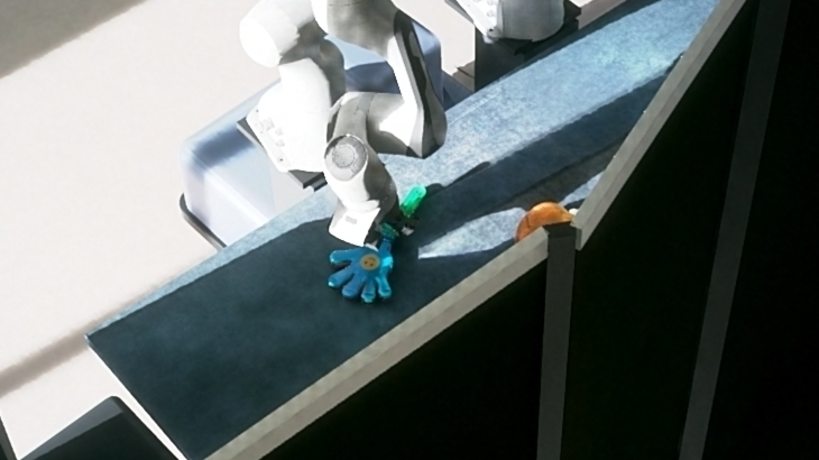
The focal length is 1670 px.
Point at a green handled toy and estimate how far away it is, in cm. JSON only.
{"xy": [361, 261], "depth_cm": 282.7}
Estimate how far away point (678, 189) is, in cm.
179.3
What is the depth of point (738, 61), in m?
1.81
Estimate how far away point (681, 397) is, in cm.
230.3
